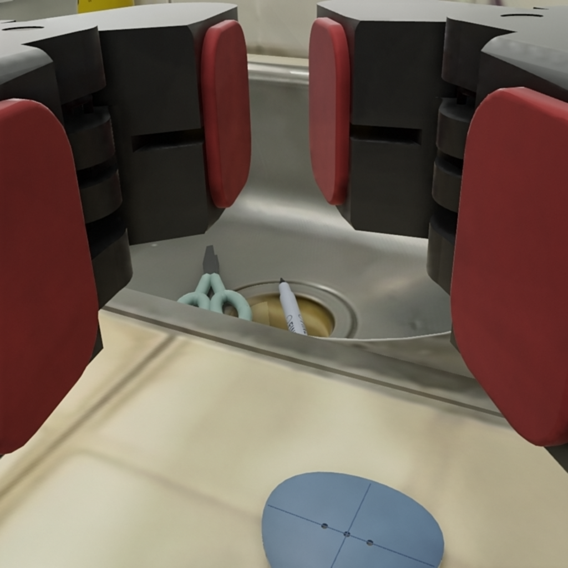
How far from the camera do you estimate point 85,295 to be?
0.270ft

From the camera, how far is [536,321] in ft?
0.212

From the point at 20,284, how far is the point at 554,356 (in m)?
0.053

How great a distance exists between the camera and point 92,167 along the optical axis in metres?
0.105

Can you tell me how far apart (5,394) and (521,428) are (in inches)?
2.10

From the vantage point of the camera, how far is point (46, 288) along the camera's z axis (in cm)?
7.3

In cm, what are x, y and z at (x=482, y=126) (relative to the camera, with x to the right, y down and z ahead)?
(2.1, -1.7, 7.2)

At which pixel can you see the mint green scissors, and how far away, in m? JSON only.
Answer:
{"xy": [211, 266], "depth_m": 0.564}

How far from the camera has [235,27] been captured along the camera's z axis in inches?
5.13

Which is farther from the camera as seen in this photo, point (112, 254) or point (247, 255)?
point (247, 255)

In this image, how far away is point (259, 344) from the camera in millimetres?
235

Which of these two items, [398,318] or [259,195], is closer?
[398,318]

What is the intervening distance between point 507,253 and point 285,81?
548 millimetres

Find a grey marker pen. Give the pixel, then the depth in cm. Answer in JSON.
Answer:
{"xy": [293, 318], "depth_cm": 48.3}

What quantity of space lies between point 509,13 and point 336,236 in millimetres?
503

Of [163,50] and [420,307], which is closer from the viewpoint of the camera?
[163,50]

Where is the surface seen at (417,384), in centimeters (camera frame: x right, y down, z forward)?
(4.3, 3.2, 21.5)

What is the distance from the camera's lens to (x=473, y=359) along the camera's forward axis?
3.15 inches

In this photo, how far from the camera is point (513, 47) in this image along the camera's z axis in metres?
0.071
